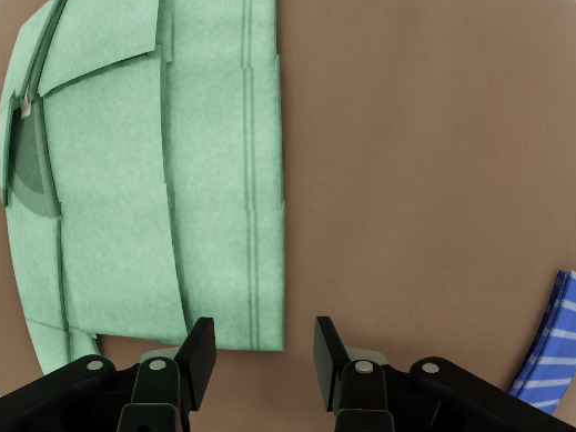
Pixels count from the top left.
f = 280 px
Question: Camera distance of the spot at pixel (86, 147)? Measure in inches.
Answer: It's about 5.0 inches away.

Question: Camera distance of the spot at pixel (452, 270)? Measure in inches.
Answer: It's about 6.1 inches away.

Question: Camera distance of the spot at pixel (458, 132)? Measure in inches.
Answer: It's about 5.9 inches away.

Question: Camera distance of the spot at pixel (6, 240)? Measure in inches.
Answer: It's about 5.6 inches away.

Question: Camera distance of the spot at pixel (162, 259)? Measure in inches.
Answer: It's about 5.3 inches away.

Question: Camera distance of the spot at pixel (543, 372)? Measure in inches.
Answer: It's about 5.7 inches away.

